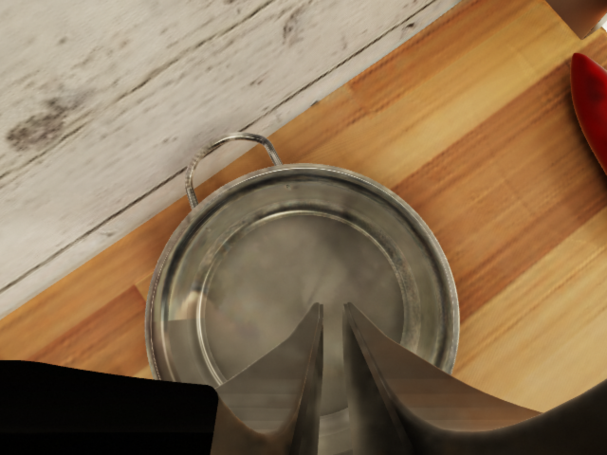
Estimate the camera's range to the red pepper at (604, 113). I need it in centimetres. approximately 15.7 cm
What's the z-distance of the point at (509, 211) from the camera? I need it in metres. approximately 0.169 m
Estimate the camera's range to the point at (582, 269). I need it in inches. approximately 6.5 in
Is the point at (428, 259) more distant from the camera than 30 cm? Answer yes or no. no
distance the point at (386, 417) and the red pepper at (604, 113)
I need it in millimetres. approximately 163 mm
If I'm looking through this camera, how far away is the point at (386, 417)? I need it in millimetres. approximately 55 mm
